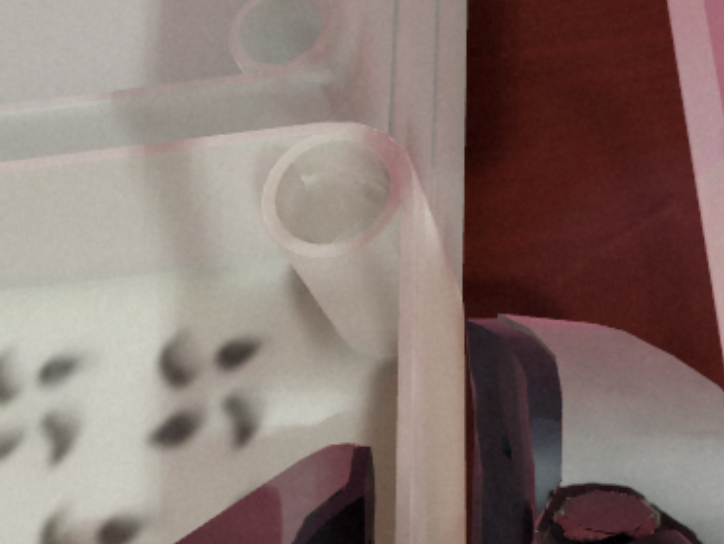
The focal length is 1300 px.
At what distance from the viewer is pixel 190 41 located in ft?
0.86

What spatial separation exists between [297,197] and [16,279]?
5.5 cm

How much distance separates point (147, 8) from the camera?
0.888ft

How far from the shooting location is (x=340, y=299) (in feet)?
0.54

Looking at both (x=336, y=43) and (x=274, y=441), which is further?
(x=336, y=43)

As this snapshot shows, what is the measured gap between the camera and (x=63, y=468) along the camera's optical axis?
185 millimetres

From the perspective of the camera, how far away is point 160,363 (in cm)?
18.8

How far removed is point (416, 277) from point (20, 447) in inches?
2.79

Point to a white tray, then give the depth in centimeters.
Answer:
(414,14), 27.3 centimeters

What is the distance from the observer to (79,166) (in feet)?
0.56

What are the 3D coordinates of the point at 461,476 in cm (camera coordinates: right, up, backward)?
(1.3, -2.7, -16.9)

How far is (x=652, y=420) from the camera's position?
4.07 inches

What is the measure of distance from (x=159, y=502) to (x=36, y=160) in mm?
48

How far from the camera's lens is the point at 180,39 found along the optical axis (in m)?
0.26

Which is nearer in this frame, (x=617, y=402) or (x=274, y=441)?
(x=617, y=402)

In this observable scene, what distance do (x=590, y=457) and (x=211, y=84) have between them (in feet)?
0.42

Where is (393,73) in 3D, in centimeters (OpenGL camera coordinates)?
(0.6, 3.8, -25.1)
